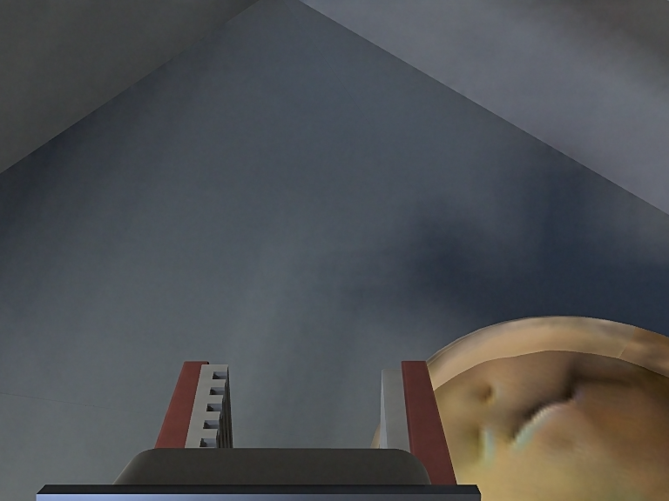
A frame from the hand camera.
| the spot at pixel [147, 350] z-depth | 31.4 centimeters. |
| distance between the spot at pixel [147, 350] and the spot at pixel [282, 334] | 4.4 centimeters. |
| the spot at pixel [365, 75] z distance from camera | 43.6 centimeters. |
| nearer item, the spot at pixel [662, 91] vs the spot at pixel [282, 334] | The spot at pixel [282, 334]. |
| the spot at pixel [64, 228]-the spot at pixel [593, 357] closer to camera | The spot at pixel [593, 357]. |
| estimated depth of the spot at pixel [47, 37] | 32.8 centimeters. |
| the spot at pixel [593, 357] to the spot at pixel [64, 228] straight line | 17.3 centimeters. |
